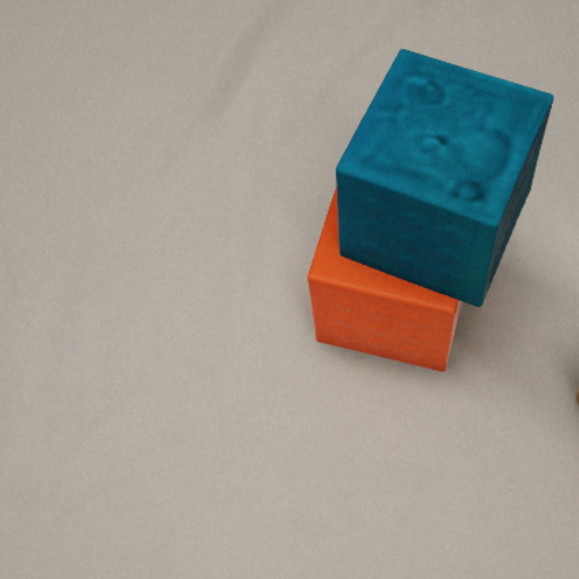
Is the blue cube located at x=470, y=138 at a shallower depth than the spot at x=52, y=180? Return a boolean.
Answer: True
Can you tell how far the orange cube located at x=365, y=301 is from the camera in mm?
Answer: I'd say 356 millimeters.
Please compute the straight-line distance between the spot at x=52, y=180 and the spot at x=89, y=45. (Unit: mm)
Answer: It comes to 80 millimeters.
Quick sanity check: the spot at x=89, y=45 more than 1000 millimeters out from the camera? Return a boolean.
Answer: False
